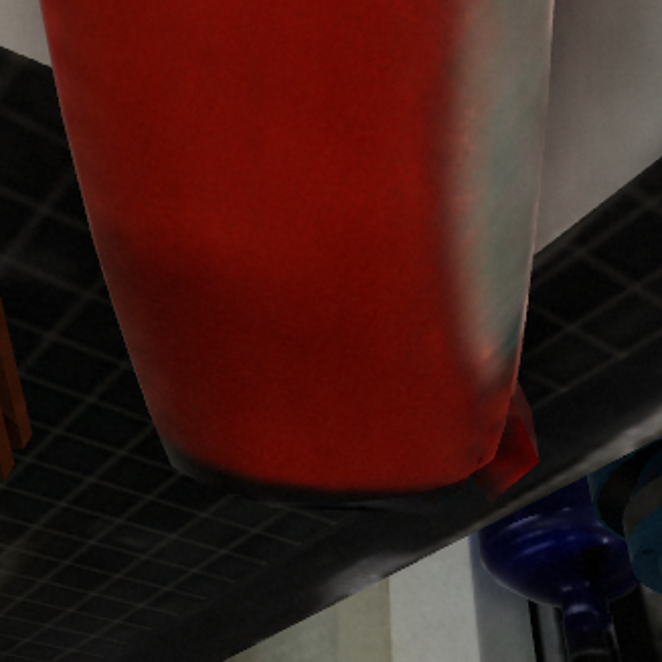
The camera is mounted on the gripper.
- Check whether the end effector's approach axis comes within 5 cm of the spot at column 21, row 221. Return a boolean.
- true
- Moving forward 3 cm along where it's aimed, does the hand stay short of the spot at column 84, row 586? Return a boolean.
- true
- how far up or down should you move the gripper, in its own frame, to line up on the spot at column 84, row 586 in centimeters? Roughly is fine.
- down by 9 cm
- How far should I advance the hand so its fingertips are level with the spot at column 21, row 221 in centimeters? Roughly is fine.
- 3 cm
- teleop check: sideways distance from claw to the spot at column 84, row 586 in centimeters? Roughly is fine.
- left by 6 cm
